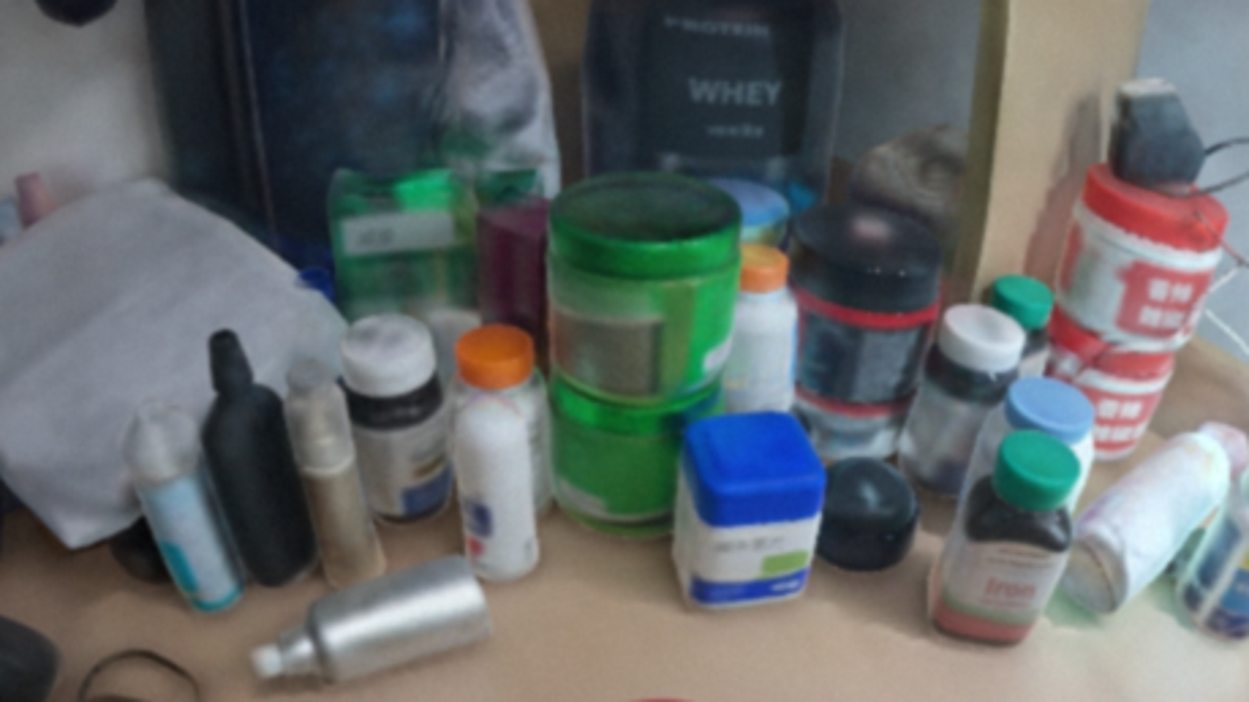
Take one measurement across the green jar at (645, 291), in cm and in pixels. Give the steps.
Physical size ~ 9.2 cm
Opposite edges: (546, 291), (736, 291)
Size in the image = 736 - 546 = 190 px
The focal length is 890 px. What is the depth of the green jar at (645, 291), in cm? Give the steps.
Distance from the camera = focal length * physical size / size in the image = 890 * 9.2 / 190 = 43.1 cm
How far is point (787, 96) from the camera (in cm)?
56.9
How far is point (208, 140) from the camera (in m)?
0.585
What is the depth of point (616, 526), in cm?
48.3
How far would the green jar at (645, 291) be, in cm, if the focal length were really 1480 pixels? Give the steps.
Distance from the camera = focal length * physical size / size in the image = 1480 * 9.2 / 190 = 71.7 cm
